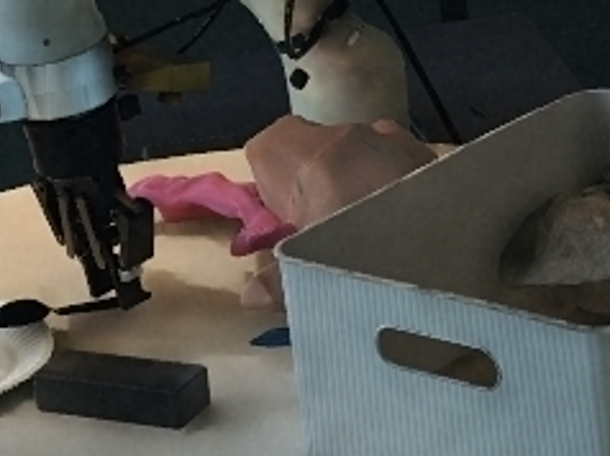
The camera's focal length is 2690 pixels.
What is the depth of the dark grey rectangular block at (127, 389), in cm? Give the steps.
True size: about 13.4 cm
Edge pixels: (33, 378), (210, 399)
Size in pixels = sqrt((210 - 33)^2 + (399 - 378)^2) = 178 px
Distance = focal length * true size / size in pixels = 2690 * 13.4 / 178 = 202.5 cm
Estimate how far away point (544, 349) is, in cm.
168.3
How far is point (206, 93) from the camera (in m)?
3.339
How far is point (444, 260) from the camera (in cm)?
196.9
